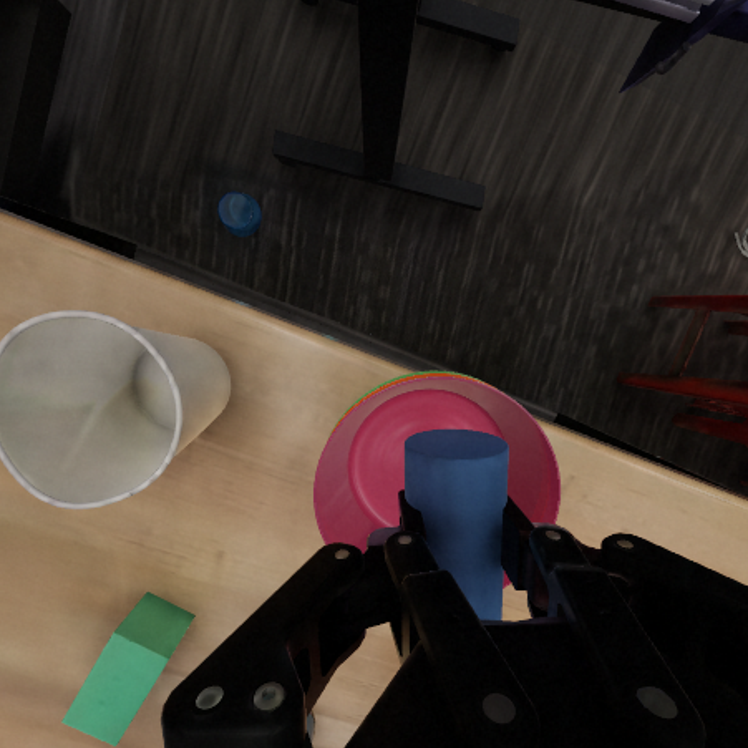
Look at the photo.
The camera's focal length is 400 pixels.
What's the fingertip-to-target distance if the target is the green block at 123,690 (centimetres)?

24.2 cm.

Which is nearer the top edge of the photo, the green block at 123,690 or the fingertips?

The fingertips.

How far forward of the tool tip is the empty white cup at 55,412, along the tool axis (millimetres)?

37 mm.

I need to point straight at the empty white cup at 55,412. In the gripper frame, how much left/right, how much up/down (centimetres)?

Left 18.0 cm / up 3.4 cm.

